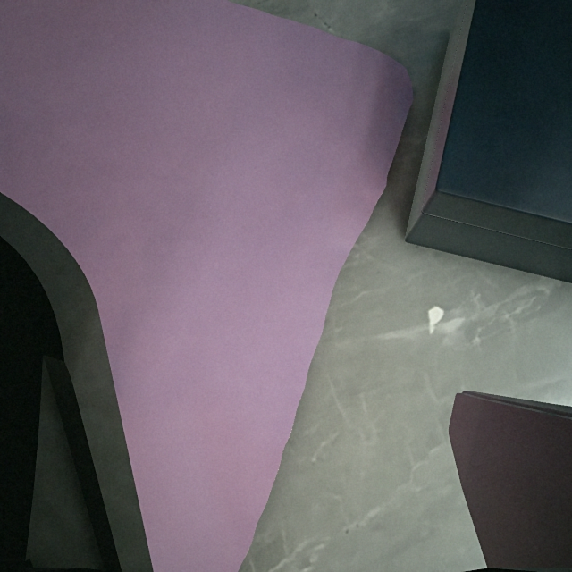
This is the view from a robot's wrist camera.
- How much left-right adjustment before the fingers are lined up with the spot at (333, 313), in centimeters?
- right 2.7 cm
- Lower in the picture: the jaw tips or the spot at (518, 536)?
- the spot at (518, 536)
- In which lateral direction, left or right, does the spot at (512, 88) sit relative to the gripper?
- right
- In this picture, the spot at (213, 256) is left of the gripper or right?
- left
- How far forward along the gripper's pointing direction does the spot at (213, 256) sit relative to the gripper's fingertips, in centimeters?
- 18.6 cm
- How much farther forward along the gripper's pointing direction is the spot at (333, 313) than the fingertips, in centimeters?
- 16.6 cm
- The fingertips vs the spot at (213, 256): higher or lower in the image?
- lower
